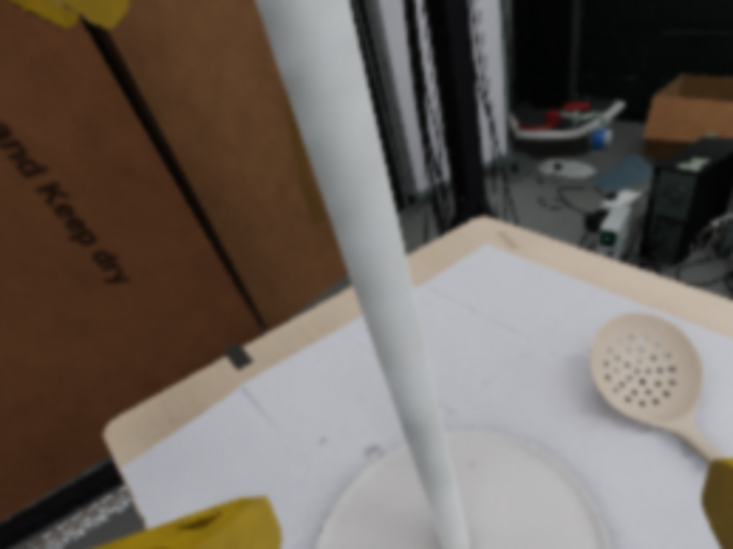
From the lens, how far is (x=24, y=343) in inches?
51.25

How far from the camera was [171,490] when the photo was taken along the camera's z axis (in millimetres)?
390

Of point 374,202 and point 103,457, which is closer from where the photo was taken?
point 374,202

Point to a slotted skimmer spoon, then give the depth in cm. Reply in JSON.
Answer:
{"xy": [680, 408], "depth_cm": 29.5}

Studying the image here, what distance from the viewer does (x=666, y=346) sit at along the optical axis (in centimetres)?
33.4

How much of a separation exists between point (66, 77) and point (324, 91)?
1.312m

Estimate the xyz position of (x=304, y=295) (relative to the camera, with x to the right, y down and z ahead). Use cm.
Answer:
(-18.9, 14.5, 189.4)

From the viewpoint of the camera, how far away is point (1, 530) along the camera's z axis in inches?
49.80

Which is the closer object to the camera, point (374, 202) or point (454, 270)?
point (374, 202)

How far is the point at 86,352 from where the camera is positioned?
1373 millimetres

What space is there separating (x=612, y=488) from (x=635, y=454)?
4.0 centimetres

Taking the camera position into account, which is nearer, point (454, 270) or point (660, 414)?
point (660, 414)

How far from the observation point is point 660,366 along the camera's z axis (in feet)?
1.083

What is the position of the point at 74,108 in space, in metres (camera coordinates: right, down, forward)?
(-0.586, -0.311, 1.255)

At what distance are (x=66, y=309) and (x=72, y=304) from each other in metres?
0.020

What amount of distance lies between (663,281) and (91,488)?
1518 millimetres

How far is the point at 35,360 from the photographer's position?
132.1cm

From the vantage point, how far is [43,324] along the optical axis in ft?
4.307
